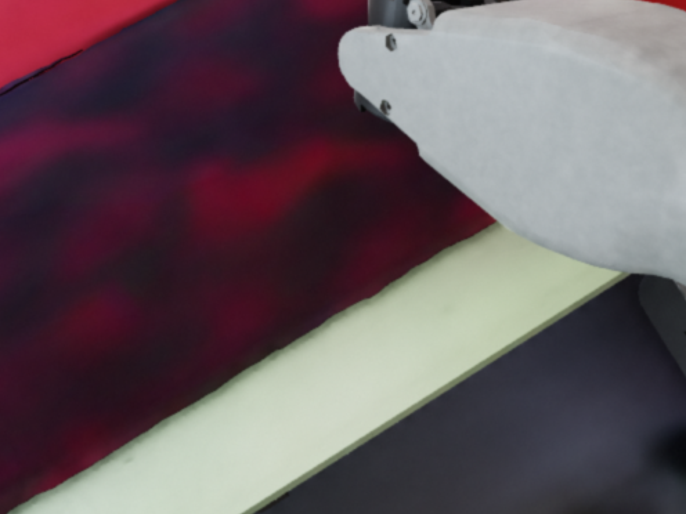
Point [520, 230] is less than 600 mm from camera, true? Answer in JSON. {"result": true}
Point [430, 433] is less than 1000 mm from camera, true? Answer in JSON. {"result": false}
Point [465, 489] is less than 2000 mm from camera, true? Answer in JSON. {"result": true}
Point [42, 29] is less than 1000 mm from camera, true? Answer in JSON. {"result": true}
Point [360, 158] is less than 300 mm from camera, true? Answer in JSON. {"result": false}
